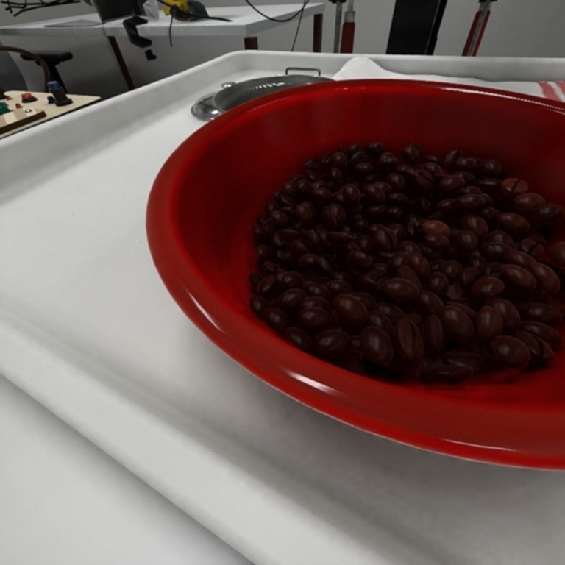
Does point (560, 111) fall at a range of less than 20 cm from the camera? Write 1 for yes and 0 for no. 1
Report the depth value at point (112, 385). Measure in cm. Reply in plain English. 7.9 cm or so.
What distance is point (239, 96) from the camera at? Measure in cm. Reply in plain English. It's roughly 22.1 cm from the lens.
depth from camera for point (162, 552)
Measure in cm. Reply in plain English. 7.2 cm or so.
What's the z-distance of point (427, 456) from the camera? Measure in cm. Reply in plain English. The depth is 8.1 cm.
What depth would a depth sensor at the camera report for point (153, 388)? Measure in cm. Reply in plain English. I'd say 9.6 cm.
